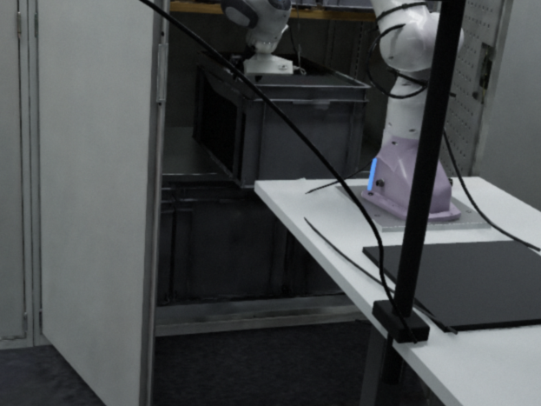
distance from camera to the point at 325,53 (meters): 3.04
distance from camera to the locker door near 100,202 (meters): 1.89
real distance the locker door near 100,202 to the point at 346,47 (meters): 1.51
camera range to the point at 150,18 (meters): 1.57
the point at 287,369 observed depth (meters): 2.39
